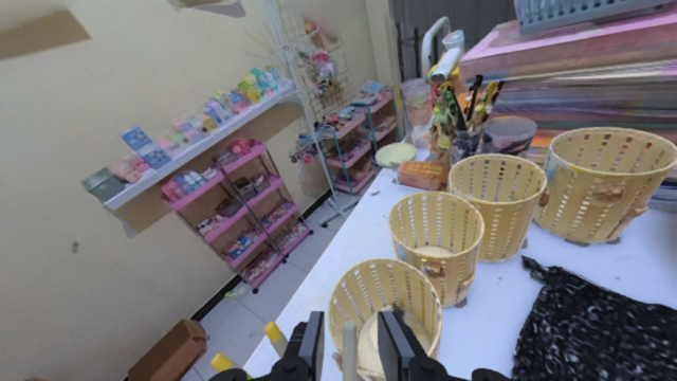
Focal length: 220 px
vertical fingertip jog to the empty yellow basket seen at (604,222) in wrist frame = 4.6 cm up
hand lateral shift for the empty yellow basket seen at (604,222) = 26.6 cm to the right
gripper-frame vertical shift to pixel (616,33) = 23.2 cm up
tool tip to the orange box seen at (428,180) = 30.7 cm
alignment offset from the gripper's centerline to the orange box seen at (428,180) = 14.2 cm to the right / 10.3 cm up
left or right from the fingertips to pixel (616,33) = right
